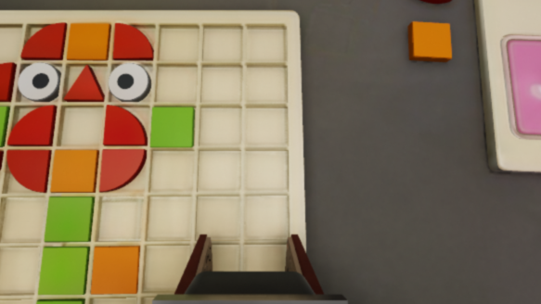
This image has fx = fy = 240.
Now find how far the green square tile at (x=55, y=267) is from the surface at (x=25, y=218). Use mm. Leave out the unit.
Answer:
37
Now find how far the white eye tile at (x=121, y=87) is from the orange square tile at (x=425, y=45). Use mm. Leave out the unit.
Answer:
202
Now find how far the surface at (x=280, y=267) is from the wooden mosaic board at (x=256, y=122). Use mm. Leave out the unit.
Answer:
90
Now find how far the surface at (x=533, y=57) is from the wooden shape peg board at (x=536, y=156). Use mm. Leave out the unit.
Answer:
68
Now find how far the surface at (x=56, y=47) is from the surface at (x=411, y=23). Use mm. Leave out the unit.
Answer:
237
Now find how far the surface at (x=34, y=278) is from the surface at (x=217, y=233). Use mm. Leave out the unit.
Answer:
109
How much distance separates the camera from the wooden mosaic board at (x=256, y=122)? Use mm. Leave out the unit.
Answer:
156
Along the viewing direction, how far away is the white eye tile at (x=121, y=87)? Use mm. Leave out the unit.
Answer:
146
